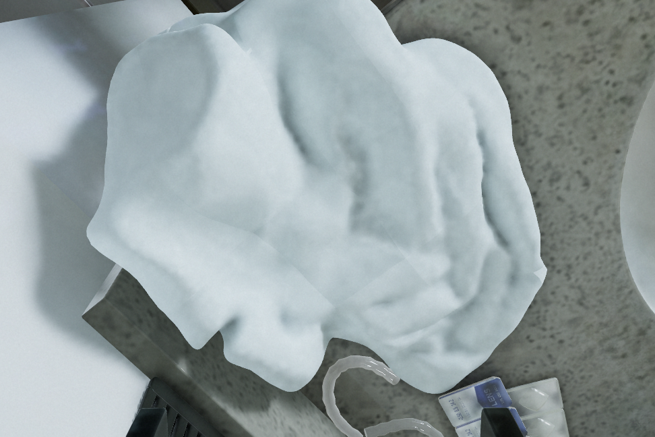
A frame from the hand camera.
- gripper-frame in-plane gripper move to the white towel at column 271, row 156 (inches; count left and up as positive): 0.9, 2.2
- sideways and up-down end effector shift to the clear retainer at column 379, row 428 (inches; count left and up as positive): -1.9, -6.4
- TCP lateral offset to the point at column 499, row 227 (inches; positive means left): -4.3
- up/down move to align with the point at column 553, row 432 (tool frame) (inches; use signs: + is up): -6.7
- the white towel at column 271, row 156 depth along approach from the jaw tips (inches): 5.1
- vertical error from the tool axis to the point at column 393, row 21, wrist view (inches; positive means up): 4.8
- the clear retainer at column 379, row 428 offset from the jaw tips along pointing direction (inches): 9.1
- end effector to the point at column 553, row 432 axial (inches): 9.3
